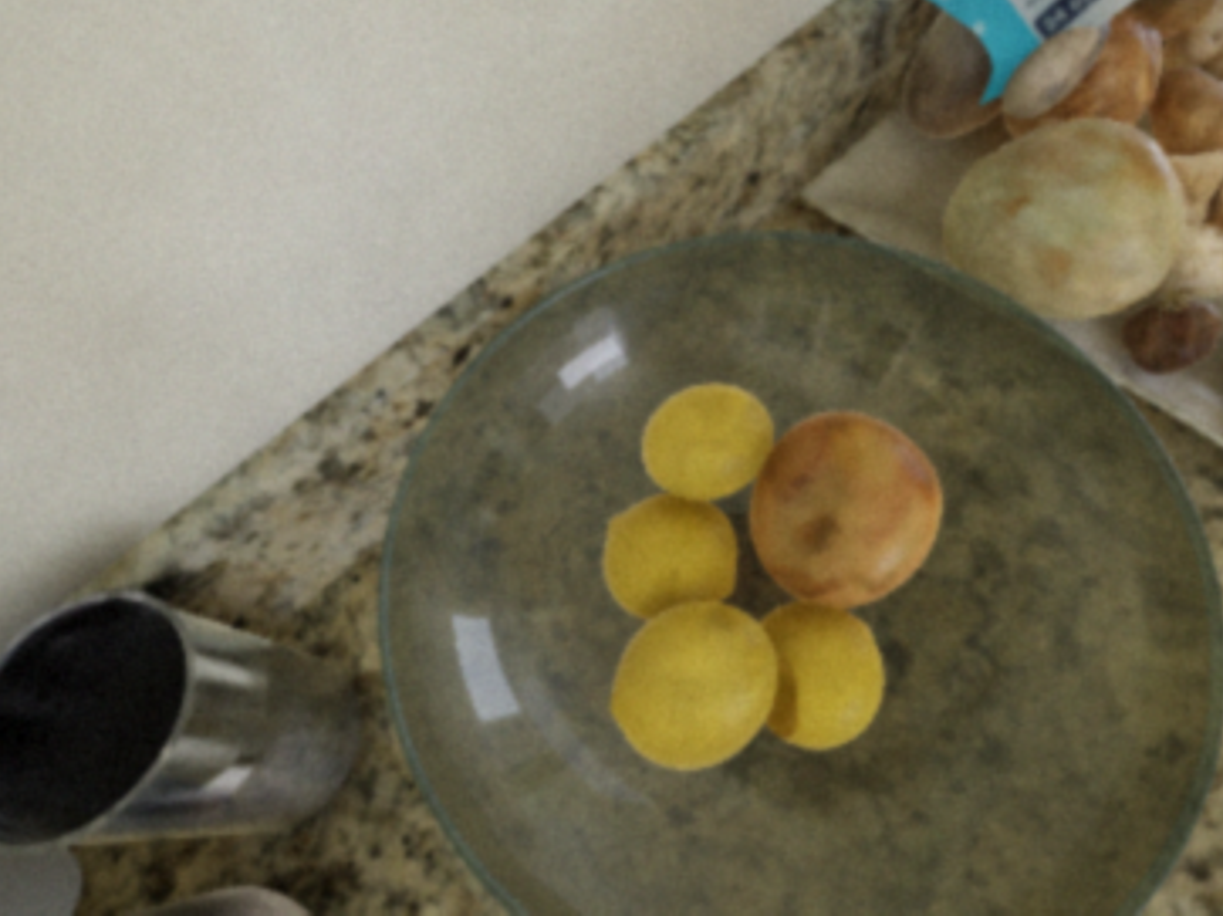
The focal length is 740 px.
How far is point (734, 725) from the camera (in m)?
0.278
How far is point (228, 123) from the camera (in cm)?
23.2
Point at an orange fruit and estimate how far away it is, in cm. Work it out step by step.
Location: (819, 485)
Endpoints: (773, 577), (911, 439)
Size in the image = √((911 − 773)² + (577 − 439)²) = 195 px
Actual size ≈ 8.0 cm
Depth = focal length × actual size ÷ size in the image = 740 × 8.0 ÷ 195 = 30.4 cm
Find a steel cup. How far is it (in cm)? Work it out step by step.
Location: (35, 772)
Endpoints: (136, 591), (160, 838)
Size in the image = √((160 − 136)² + (838 − 591)²) = 248 px
Actual size ≈ 9.0 cm
Depth = focal length × actual size ÷ size in the image = 740 × 9.0 ÷ 248 = 26.9 cm
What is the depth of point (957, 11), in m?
0.348
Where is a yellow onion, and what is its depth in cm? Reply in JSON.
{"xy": [1096, 214], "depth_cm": 31.4}
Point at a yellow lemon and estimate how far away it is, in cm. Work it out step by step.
Location: (680, 451)
Endpoints: (641, 442), (773, 442)
Size in the image = 773 − 641 = 132 px
Actual size ≈ 5.7 cm
Depth = focal length × actual size ÷ size in the image = 740 × 5.7 ÷ 132 = 32.0 cm
